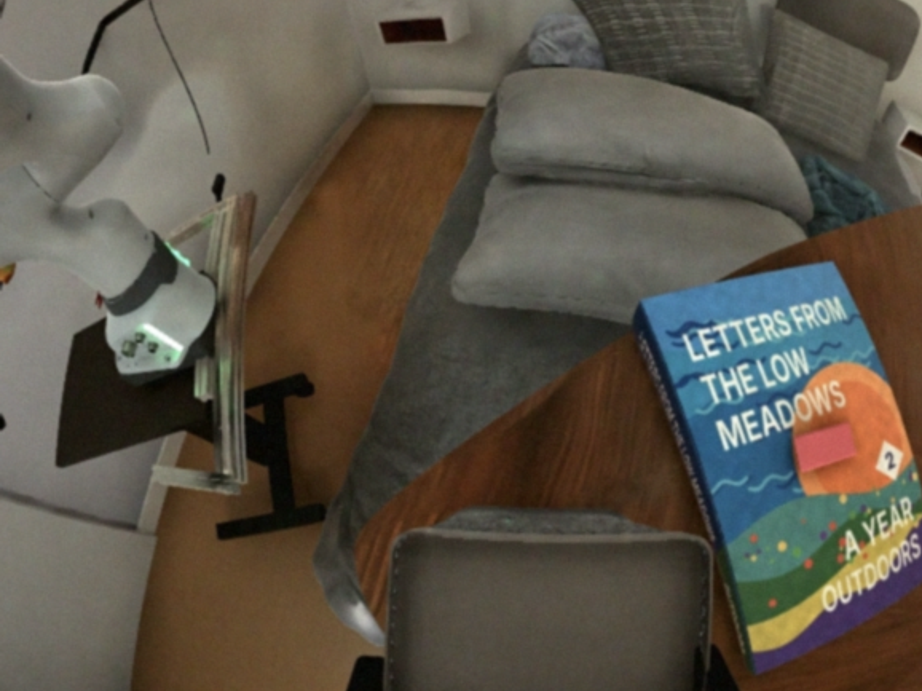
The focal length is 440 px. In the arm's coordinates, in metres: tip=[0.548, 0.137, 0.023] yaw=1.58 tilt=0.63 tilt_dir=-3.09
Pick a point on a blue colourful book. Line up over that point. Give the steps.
Blue colourful book: at (846, 557)
Where the gripper would land: (538, 636)
Gap right in the picture ≈ 0.188 m
Gap up in the picture ≈ 0.004 m
Picture right, in the arm's axes = (cos(yaw), sin(yaw)) = (cos(1.58), sin(1.58)) = (-0.009, 1.000)
Picture up, in the arm's axes = (-sin(yaw), cos(yaw)) = (-1.000, -0.009)
Move = gap right · picture right + gap up · picture up = 0.188 · (-0.009, 1.000) + 0.004 · (-1.000, -0.009) = (-0.006, 0.188) m
Goal = tip + move = (0.548, 0.137) + (-0.006, 0.188) = (0.542, 0.325) m
Length of the move = √((-0.006)² + 0.188²) = 0.188 m
Already lined up (within 0.02 m)? 0.188 ≥ 0.02, so no
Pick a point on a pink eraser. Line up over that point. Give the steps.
Pink eraser: at (830, 449)
Where the gripper would land: (538, 636)
Gap right in the picture ≈ 0.173 m
Gap up in the picture ≈ 0.070 m
Picture right, in the arm's axes = (cos(yaw), sin(yaw)) = (cos(1.58), sin(1.58)) = (-0.009, 1.000)
Picture up, in the arm's axes = (-sin(yaw), cos(yaw)) = (-1.000, -0.009)
Move = gap right · picture right + gap up · picture up = 0.173 · (-0.009, 1.000) + 0.070 · (-1.000, -0.009) = (-0.072, 0.172) m
Goal = tip + move = (0.548, 0.137) + (-0.072, 0.172) = (0.476, 0.309) m
Length of the move = √((-0.072)² + 0.172²) = 0.186 m
Already lined up (within 0.02 m)? 0.186 ≥ 0.02, so no
